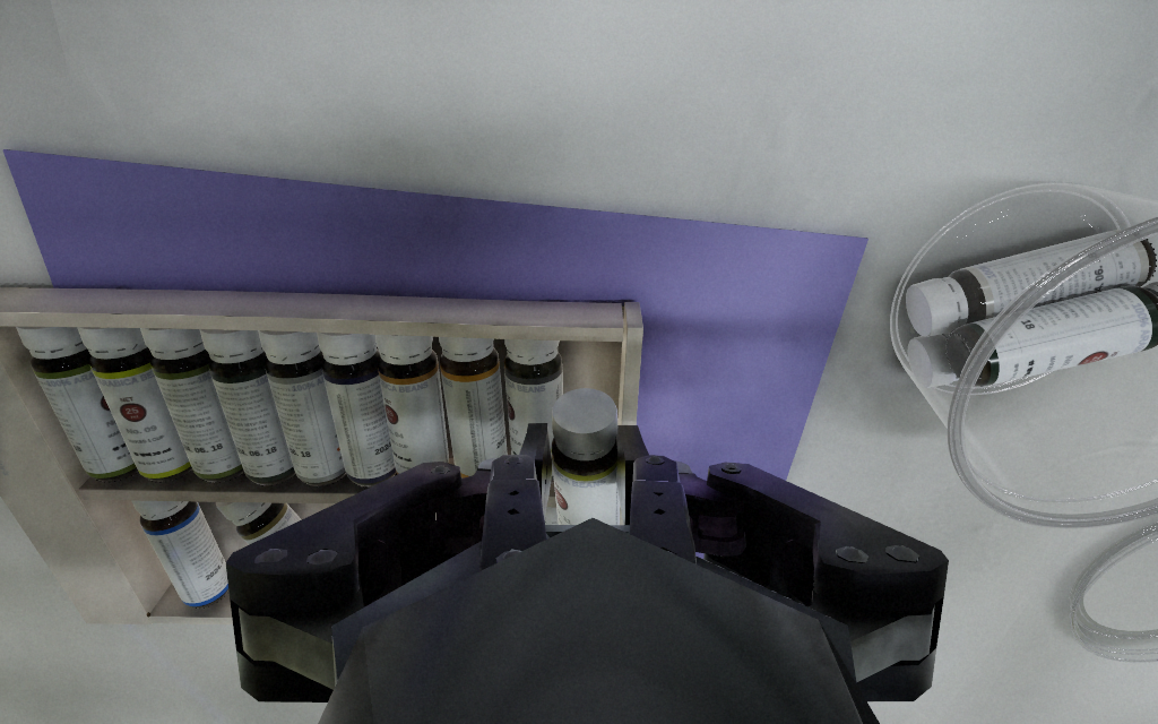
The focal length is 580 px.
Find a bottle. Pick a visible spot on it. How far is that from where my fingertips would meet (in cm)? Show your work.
Where the fingertips would meet: pixel (584, 453), depth ~ 20.1 cm
Bottle: pixel (412, 436), depth ~ 24.5 cm
Forward = object depth - fingertip depth = 24.5 - 20.1 = 4.4 cm
Right of the fingertips ~ -7.2 cm
Down from the fingertips ~ 0.0 cm
Total distance = sqrt(forward**2 + right**2 + down**2) = sqrt(4.4**2 + (-7.2)**2 + 0.0**2) = 8.4 cm
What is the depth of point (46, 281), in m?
0.24
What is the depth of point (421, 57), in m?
0.20
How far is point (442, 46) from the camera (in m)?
0.20
